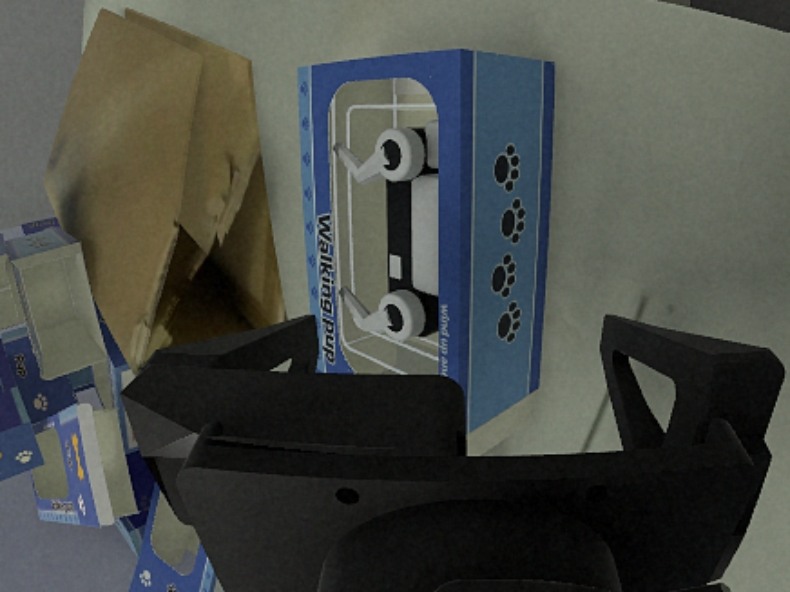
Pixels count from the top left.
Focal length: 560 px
**how far is the point at (520, 390) off the gripper centerline, left or right?
[A] left by 3.4 cm
[B] right by 3.4 cm**
[B]

**how far is the blue toy box @ (506, 125) off the gripper centerline, left or right?
[A] right by 2.1 cm
[B] left by 2.1 cm**
[A]

**how far is the point at (218, 129) off the gripper centerline, left or right?
[A] left by 22.6 cm
[B] right by 22.6 cm**
[A]

**how far is the point at (334, 67) off the gripper centerline, left or right?
[A] right by 6.0 cm
[B] left by 6.0 cm**
[B]

**The blue toy box @ (506, 125): how far in front of the fingers, along the direction the hand points?
[A] 3.9 cm
[B] 2.0 cm
[C] 7.8 cm**
[C]

**Depth estimate for the point at (218, 129), please.
[A] 49.5 cm
[B] 222.4 cm
[C] 23.3 cm
[D] 104.9 cm**
[A]

